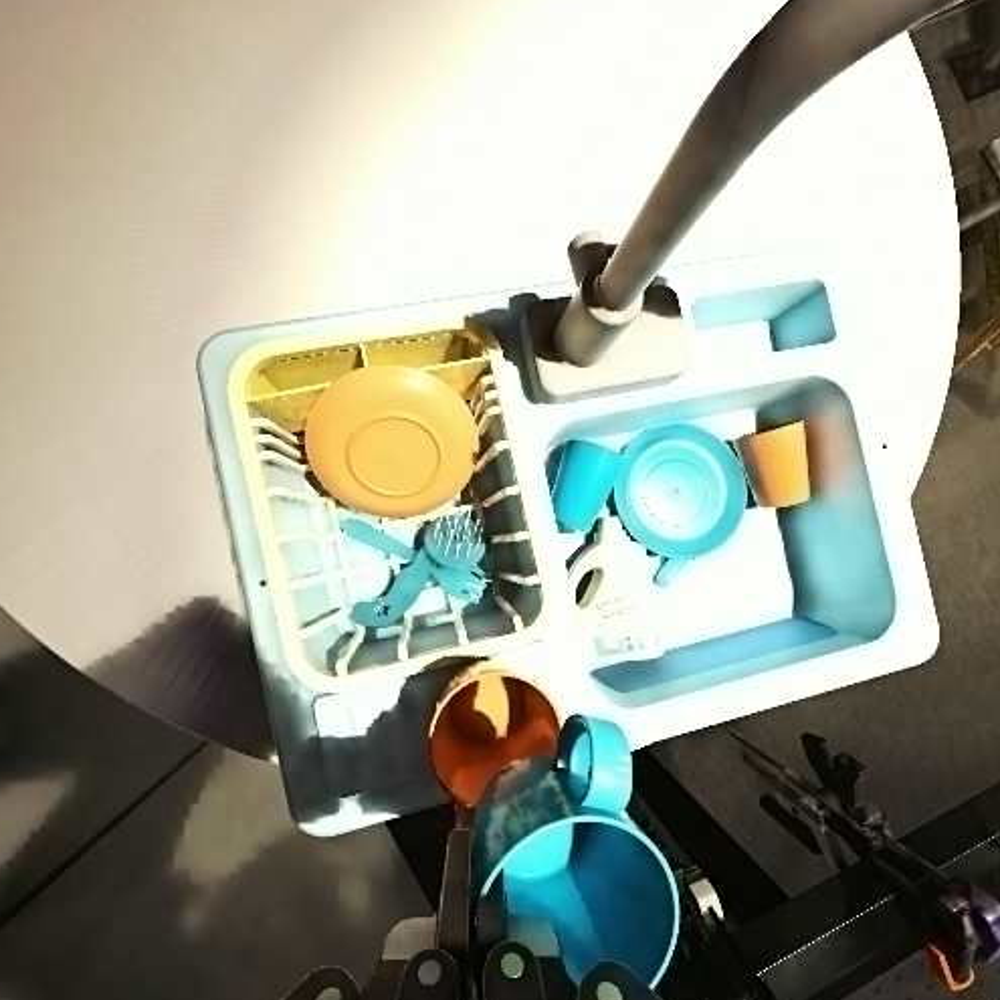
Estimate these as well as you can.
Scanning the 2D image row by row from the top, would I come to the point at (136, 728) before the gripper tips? Yes.
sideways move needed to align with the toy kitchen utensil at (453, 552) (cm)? 1.7cm left, more or less.
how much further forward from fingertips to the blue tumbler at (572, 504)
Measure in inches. Roughly 4.8in.
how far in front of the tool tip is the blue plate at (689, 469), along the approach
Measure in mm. 161mm.
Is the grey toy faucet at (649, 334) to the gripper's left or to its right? right
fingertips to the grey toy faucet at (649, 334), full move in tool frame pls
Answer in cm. The gripper should go 9.0cm right, 20.9cm up and 8.1cm forward.
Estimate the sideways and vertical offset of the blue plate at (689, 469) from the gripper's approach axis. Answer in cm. The alignment correction needed for the blue plate at (689, 469) in the gripper frame is 15.2cm right and 15.0cm up.
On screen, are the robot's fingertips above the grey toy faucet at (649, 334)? No.
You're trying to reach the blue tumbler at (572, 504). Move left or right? My answer: right.
